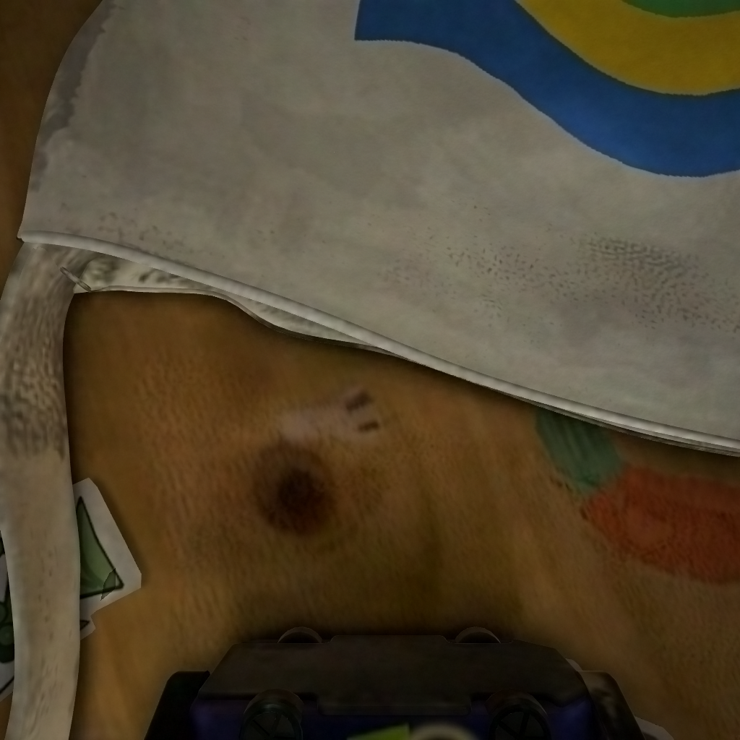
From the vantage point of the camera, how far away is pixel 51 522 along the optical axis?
0.099m

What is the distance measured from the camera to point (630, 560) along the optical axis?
0.111 m

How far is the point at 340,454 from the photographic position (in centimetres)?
11.4

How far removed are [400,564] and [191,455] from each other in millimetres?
54

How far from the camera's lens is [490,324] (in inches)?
4.20

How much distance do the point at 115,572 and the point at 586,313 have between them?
0.120 meters

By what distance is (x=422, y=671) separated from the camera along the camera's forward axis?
0.089 metres

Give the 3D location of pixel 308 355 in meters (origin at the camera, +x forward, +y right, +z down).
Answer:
(0.118, -0.015, -0.004)

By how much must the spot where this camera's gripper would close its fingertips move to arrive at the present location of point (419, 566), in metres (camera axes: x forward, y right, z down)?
(0.014, 0.007, -0.015)

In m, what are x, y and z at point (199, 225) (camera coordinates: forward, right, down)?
(0.094, -0.033, -0.028)

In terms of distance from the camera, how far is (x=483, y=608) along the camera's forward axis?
0.109 metres

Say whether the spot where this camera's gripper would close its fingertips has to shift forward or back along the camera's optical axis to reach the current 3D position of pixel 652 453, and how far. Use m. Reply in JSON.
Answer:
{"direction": "forward", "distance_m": 0.018}

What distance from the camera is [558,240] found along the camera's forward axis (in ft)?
0.383

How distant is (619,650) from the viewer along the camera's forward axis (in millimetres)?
108

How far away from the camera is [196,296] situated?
4.72 inches

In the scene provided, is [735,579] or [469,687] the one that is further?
[735,579]

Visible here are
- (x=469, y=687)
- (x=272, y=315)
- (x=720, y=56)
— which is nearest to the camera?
(x=469, y=687)

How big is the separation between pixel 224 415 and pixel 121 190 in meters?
0.052

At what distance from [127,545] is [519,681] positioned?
0.086 metres

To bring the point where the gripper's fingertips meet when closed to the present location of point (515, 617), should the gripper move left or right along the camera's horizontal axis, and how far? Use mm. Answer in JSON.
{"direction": "right", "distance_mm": 28}

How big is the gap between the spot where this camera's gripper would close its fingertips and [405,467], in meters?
0.041

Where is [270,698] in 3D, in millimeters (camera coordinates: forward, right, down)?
(77, -16, 51)

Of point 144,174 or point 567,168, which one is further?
point 567,168

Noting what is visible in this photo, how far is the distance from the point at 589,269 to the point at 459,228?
0.032 meters

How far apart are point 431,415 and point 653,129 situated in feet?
0.292

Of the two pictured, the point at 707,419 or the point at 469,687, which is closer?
the point at 469,687

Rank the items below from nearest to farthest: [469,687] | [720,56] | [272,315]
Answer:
[469,687] → [272,315] → [720,56]
